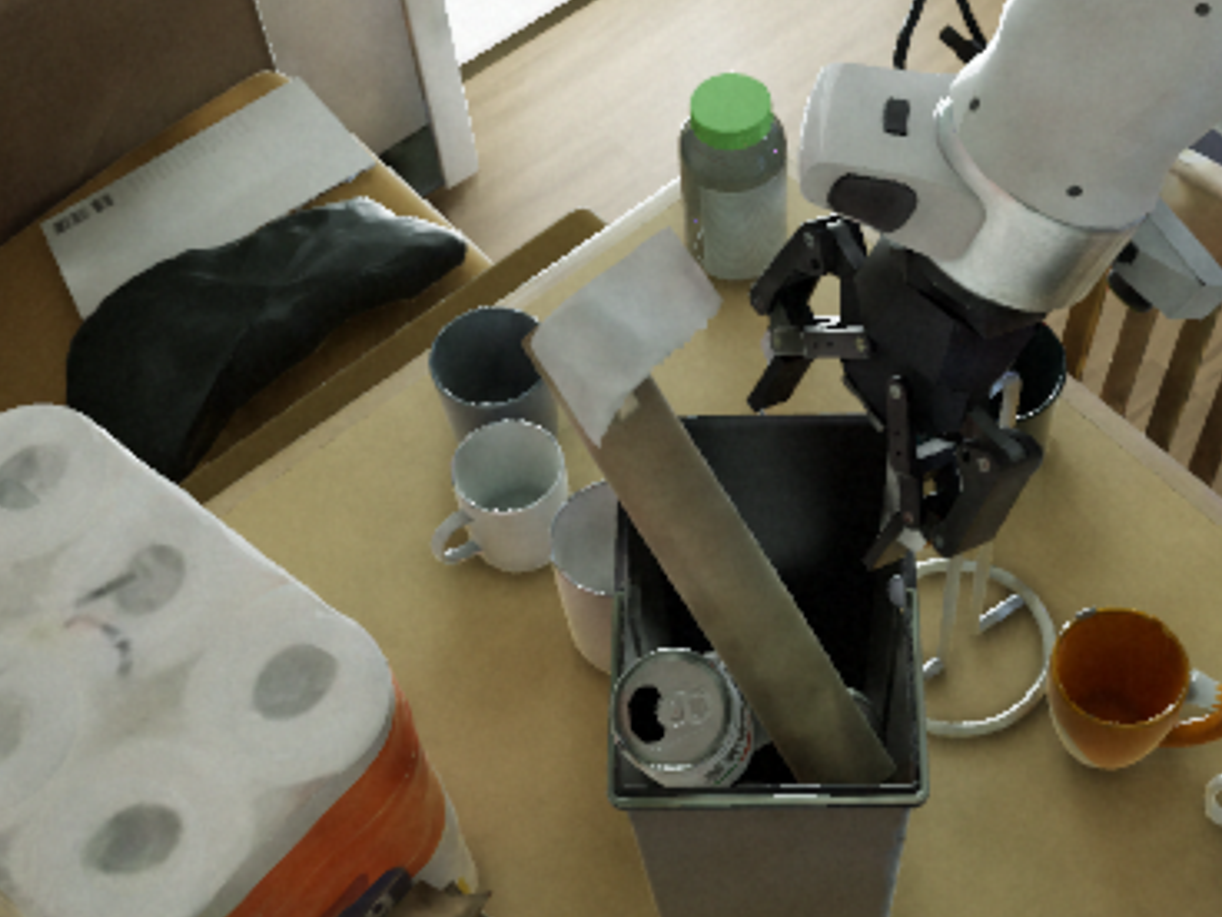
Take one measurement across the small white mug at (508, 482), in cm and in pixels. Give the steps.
Real span ≈ 10.2 cm
Edges: (488, 562), (524, 422)
Apparent span = √((524 - 488)² + (562 - 422)²) = 145 px
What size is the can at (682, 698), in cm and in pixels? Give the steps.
Real span ≈ 6.2 cm
Edges: (682, 648), (682, 787)
Apparent span = 787 - 648 = 139 px
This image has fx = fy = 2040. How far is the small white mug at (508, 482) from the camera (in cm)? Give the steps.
Depth = focal length · real span / apparent span = 2040 · 10.2 / 145 = 143.5 cm
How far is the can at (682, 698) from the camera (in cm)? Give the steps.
Depth = focal length · real span / apparent span = 2040 · 6.2 / 139 = 91.0 cm
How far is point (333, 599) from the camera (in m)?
1.427
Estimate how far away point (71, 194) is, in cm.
206.1
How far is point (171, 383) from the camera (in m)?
1.839
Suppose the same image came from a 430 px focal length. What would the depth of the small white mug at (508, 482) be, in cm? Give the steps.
Depth = focal length · real span / apparent span = 430 · 10.2 / 145 = 30.2 cm
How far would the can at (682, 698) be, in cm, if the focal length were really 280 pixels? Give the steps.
Depth = focal length · real span / apparent span = 280 · 6.2 / 139 = 12.5 cm
